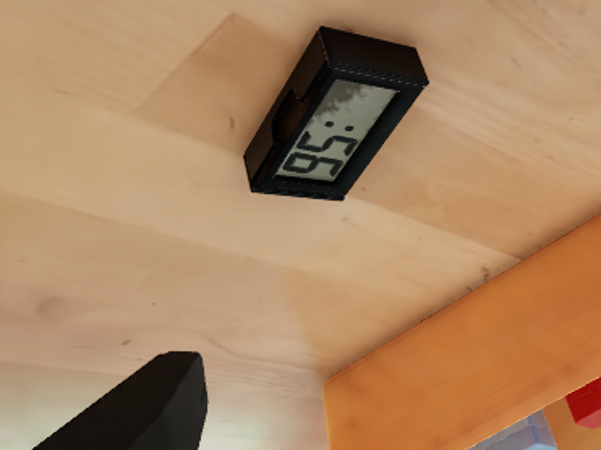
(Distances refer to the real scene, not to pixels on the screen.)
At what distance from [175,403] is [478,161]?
0.241 metres

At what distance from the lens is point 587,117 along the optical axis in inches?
12.69

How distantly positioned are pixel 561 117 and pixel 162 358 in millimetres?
239

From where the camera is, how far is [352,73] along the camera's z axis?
0.256 m

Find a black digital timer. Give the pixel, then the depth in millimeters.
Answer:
(328, 156), 289 millimeters

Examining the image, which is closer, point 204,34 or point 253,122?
point 204,34

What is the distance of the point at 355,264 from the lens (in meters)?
0.375

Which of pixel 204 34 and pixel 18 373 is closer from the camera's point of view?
pixel 204 34

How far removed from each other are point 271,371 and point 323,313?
53 mm

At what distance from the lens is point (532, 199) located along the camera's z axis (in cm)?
36.3

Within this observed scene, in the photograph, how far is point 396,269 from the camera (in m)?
0.386

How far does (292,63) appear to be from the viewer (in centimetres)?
27.1

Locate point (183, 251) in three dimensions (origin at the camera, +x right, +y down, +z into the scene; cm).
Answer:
(-4.0, 0.9, 34.2)

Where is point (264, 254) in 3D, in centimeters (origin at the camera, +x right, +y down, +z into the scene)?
(-1.2, 1.1, 35.5)

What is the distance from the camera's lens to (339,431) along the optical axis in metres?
0.439

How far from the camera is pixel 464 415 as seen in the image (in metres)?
0.394

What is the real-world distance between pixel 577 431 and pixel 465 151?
0.284 meters
